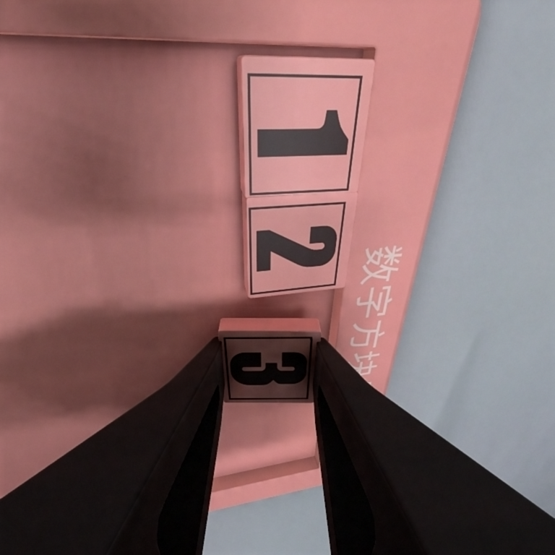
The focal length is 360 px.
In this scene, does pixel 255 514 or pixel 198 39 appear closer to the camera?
pixel 198 39

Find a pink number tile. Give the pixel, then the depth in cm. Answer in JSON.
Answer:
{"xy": [274, 366], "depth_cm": 11.0}

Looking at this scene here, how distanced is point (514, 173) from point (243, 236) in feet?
0.299

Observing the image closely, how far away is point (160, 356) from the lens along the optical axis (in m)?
0.114

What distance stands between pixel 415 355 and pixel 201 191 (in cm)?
11.2

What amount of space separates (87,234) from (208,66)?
1.94 inches

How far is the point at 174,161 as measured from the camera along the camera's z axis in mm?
86

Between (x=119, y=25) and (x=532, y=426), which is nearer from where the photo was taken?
(x=119, y=25)

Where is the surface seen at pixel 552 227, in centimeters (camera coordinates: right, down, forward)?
(10.2, -1.9, 13.2)

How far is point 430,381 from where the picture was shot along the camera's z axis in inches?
6.38

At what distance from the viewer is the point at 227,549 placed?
0.196m

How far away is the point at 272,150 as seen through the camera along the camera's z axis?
8.3cm

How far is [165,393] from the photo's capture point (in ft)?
0.238

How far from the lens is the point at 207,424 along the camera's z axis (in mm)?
97

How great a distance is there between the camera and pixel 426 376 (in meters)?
0.160

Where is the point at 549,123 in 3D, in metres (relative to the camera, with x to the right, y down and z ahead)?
(0.084, -0.047, 0.110)

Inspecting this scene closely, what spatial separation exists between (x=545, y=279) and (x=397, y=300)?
0.076 m

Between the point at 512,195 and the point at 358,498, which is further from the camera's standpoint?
the point at 512,195
